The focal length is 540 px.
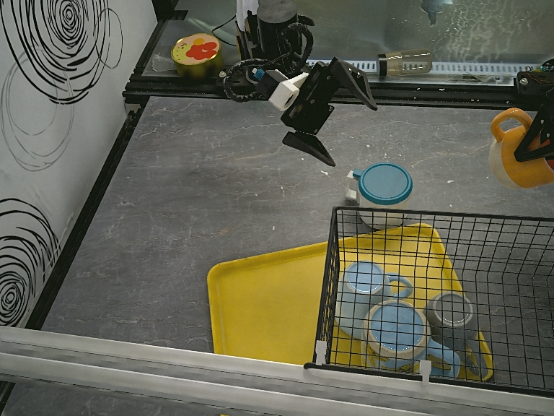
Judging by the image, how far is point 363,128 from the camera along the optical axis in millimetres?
1048

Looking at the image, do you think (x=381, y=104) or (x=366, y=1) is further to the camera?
(x=366, y=1)

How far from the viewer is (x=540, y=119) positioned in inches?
26.66

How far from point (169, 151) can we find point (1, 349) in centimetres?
72.6

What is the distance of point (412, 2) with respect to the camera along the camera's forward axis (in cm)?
127.7

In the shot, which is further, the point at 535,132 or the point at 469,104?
the point at 469,104

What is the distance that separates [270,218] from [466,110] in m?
0.447

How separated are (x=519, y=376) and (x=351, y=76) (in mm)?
466

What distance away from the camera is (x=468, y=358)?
728 mm

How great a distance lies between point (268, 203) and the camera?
37.85 inches

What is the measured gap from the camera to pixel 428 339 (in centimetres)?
65.8

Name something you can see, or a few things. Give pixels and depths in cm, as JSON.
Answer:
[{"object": "black wire basket", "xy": [331, 237], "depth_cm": 43.3}, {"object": "clear jar", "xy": [420, 58], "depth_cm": 108.0}, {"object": "two-tone mug", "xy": [537, 175], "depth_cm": 71.5}]

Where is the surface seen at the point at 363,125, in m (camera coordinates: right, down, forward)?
(0.170, -0.163, 1.054)

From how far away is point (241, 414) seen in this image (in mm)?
343

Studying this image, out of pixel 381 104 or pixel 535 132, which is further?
pixel 381 104

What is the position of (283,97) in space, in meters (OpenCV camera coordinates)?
(0.009, -0.140, 0.682)

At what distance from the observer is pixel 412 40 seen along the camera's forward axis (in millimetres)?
1189

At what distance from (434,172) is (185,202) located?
454 mm
